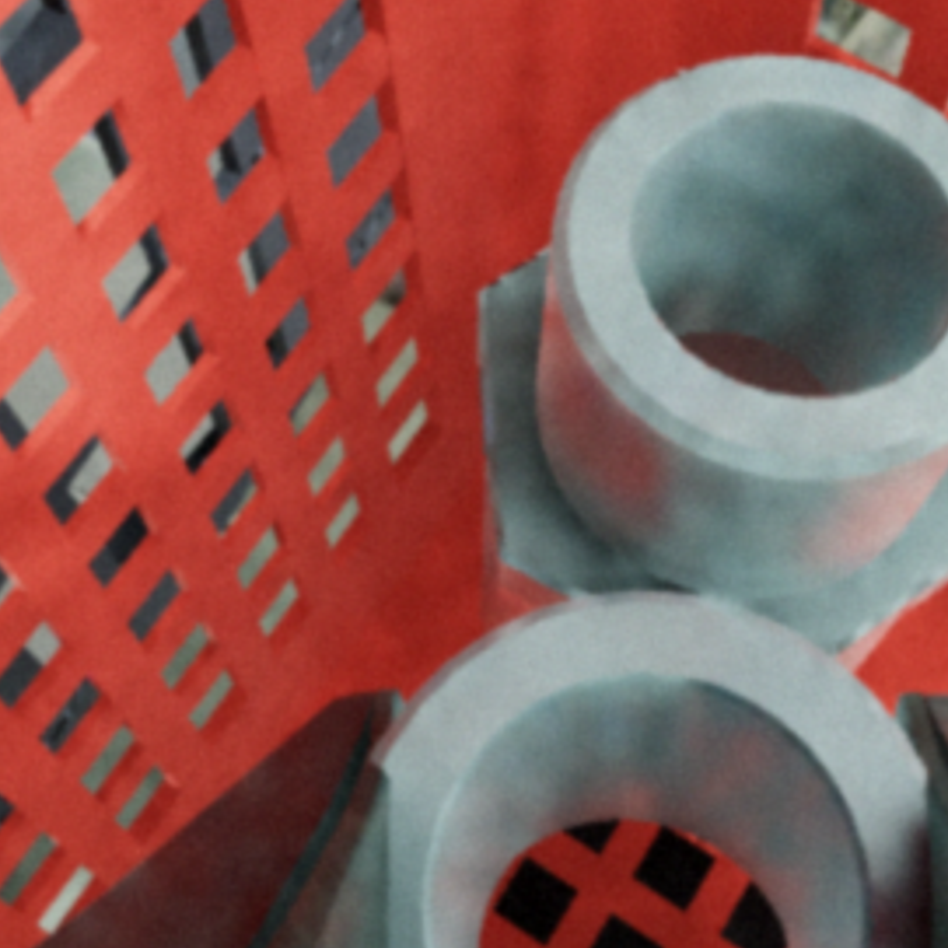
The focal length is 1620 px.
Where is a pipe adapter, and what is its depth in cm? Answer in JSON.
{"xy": [795, 750], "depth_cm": 6.6}
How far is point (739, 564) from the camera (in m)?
0.090
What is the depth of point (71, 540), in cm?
8.6
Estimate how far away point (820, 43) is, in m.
0.102
